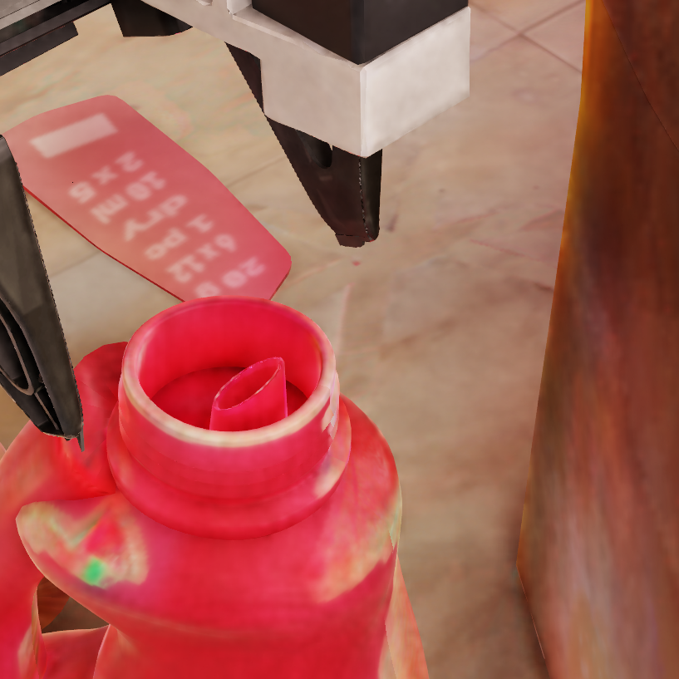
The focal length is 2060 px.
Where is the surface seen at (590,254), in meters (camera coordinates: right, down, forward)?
(0.073, -0.025, 0.596)

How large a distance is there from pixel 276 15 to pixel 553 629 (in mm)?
354

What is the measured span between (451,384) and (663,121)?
294mm

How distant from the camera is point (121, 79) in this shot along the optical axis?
0.93m

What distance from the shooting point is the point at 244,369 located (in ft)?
1.68

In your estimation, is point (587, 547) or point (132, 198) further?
point (132, 198)

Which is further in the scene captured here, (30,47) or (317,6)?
(30,47)

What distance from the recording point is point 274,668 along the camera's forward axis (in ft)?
1.70

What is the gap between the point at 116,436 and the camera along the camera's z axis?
0.51 m

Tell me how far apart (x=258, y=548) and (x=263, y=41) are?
163 mm

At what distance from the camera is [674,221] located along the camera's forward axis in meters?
0.51

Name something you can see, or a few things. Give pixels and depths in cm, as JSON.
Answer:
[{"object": "flat red label", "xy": [212, 232], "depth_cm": 84.9}]

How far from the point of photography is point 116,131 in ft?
2.94

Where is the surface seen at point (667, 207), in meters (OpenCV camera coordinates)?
(0.082, -0.033, 0.516)

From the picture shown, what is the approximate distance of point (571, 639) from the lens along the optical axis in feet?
2.15

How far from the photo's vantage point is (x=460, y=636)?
2.305ft

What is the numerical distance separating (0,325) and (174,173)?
1.425 feet
